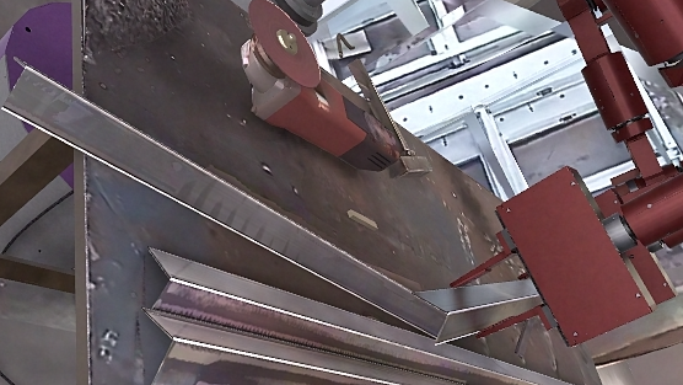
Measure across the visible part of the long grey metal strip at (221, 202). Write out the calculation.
Real size: about 3.6 cm
Endpoints: (211, 220), (232, 184)
Size in pixels = sqrt((232 - 211)^2 + (220 - 184)^2) = 42 px
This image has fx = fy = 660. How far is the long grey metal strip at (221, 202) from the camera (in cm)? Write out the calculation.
Depth = focal length * real size / size in pixels = 660 * 3.6 / 42 = 56.6 cm
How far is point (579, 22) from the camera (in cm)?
117.3
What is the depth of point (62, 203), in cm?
114.0
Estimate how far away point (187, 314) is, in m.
0.49
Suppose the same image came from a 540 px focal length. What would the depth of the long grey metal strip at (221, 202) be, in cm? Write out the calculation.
Depth = focal length * real size / size in pixels = 540 * 3.6 / 42 = 46.3 cm
